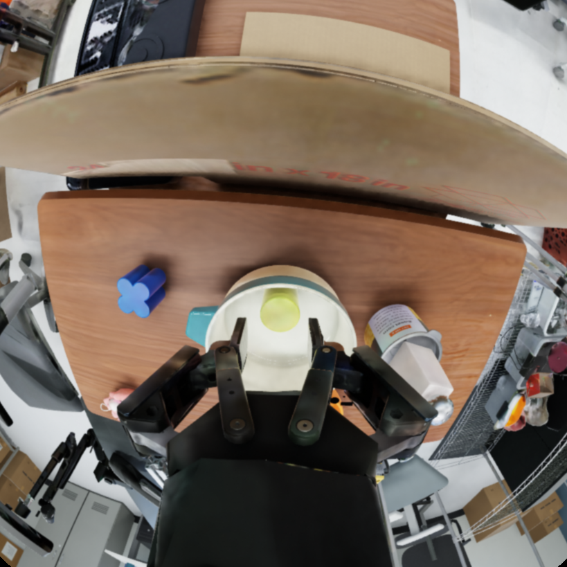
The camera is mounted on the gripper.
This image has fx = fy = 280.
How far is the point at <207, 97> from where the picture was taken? 8.7 centimetres, roughly.
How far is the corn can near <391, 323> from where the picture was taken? 24.5 centimetres, roughly.
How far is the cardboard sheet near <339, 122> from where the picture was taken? 10.5 centimetres, roughly.
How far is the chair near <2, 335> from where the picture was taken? 62.1 centimetres, roughly.
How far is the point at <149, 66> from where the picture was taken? 6.3 centimetres, roughly.
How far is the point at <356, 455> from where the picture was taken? 8.7 centimetres, roughly.
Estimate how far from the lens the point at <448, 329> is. Approximately 28.6 centimetres.
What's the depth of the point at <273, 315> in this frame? Maybe 20.8 centimetres.
